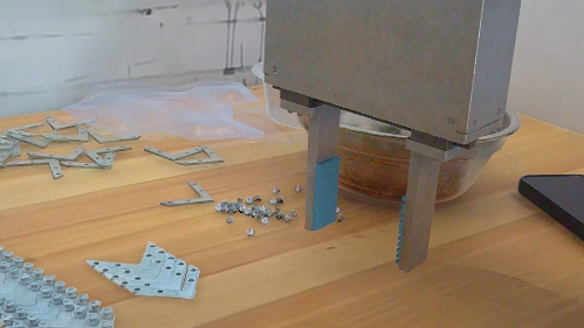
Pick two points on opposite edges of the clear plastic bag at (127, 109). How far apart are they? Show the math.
Physical size ≈ 17.4 cm
Opposite edges: (61, 109), (232, 109)
Apparent size = 232 − 61 = 171 px
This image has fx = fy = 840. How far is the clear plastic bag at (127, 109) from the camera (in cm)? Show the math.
Depth = focal length × physical size ÷ apparent size = 840 × 17.4 ÷ 171 = 85.5 cm
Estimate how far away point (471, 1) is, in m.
0.419
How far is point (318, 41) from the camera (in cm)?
49.0
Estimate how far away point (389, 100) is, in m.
0.466
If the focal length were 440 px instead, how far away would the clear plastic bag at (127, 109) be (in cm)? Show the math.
Depth = focal length × physical size ÷ apparent size = 440 × 17.4 ÷ 171 = 44.8 cm
